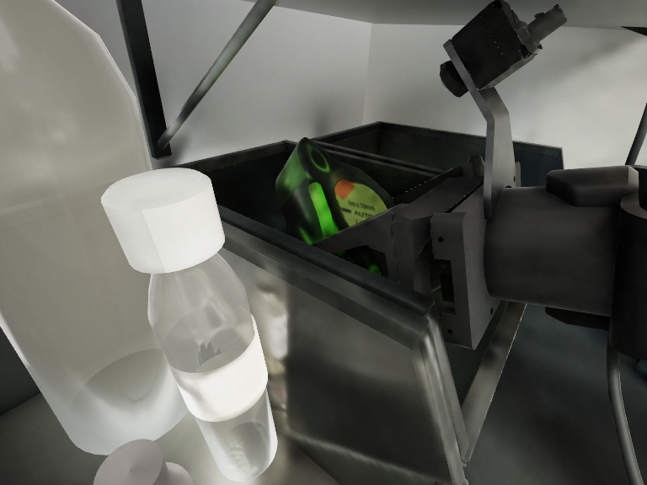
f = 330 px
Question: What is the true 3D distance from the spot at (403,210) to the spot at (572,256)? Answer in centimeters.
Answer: 6.7 cm

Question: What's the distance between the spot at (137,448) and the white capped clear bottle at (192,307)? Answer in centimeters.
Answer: 4.0 cm

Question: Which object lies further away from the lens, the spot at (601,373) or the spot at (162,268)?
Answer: the spot at (601,373)

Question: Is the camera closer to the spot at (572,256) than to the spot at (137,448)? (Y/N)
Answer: N

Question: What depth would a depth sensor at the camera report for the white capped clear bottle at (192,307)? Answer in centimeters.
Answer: 10.9 cm

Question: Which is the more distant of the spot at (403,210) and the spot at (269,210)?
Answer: the spot at (269,210)

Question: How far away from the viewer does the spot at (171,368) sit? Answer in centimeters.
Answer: 12.5 cm

